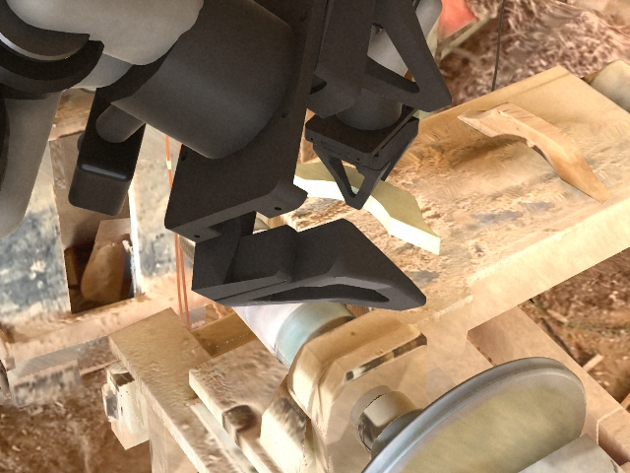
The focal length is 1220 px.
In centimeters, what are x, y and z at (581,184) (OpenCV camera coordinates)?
(25.9, -5.0, 118.5)

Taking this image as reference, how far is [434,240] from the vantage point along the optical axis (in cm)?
103.5

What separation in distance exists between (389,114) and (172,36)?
0.618m

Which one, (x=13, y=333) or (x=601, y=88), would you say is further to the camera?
(x=13, y=333)

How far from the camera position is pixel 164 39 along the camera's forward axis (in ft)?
1.284

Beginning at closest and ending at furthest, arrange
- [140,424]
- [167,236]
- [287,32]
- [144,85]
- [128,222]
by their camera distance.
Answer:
[144,85] < [287,32] < [140,424] < [167,236] < [128,222]

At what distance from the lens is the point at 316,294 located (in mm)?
465

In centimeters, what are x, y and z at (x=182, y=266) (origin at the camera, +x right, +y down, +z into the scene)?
(-19.1, 4.3, 176.0)

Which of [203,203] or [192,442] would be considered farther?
[192,442]

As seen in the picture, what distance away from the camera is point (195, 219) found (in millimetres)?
432

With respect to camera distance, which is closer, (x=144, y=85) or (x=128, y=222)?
(x=144, y=85)

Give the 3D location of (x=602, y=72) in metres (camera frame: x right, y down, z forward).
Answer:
(0.320, -0.182, 1.356)

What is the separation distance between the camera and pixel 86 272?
2196 mm

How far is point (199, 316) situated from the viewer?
219.5 cm

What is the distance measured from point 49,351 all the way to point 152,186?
341mm

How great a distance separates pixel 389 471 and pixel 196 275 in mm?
454

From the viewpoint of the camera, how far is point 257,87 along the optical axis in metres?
0.415

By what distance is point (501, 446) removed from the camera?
0.950m

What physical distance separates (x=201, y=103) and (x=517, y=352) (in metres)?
1.007

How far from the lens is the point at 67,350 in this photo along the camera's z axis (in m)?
2.102

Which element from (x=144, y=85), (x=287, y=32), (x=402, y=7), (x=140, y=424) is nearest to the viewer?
(x=144, y=85)

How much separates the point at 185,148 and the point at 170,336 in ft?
2.870

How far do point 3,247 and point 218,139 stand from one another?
1.543 m
